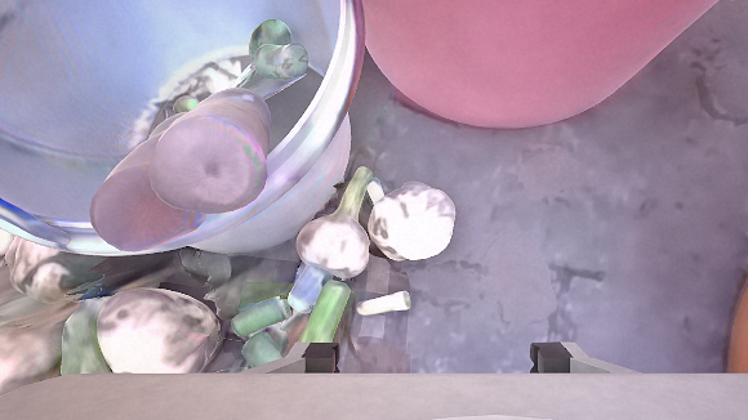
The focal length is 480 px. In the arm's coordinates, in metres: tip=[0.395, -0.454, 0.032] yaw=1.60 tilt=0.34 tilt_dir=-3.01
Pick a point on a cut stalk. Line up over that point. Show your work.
Cut stalk: at (283, 62)
Going straight down, the gripper lands at: (433, 355)
Error right in the image ≈ -0.078 m
Error up in the image ≈ 0.146 m
Image right, in the arm's axes = (cos(yaw), sin(yaw)) = (cos(1.60), sin(1.60)) = (-0.029, 1.000)
Image up, in the arm's axes = (-sin(yaw), cos(yaw)) = (-1.000, -0.029)
Move = error right × image right + error up × image up = -0.078 × (-0.029, 1.000) + 0.146 × (-1.000, -0.029) = (-0.144, -0.082) m
Goal = tip + move = (0.395, -0.454) + (-0.144, -0.082) = (0.251, -0.536) m
Distance to move = √((-0.144)² + (-0.082)²) = 0.166 m
Lined up to begin with (within 0.02 m)? 0.166 ≥ 0.02, so no
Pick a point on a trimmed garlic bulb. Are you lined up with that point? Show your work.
Trimmed garlic bulb: at (406, 219)
Going straight down, the gripper lands at: (433, 355)
Error right in the image ≈ -0.014 m
Error up in the image ≈ 0.070 m
Image right, in the arm's axes = (cos(yaw), sin(yaw)) = (cos(1.60), sin(1.60)) = (-0.029, 1.000)
Image up, in the arm's axes = (-sin(yaw), cos(yaw)) = (-1.000, -0.029)
Move = error right × image right + error up × image up = -0.014 × (-0.029, 1.000) + 0.070 × (-1.000, -0.029) = (-0.070, -0.016) m
Goal = tip + move = (0.395, -0.454) + (-0.070, -0.016) = (0.325, -0.470) m
Distance to move = √((-0.070)² + (-0.016)²) = 0.072 m
Lined up (within 0.02 m)? 0.072 ≥ 0.02, so no
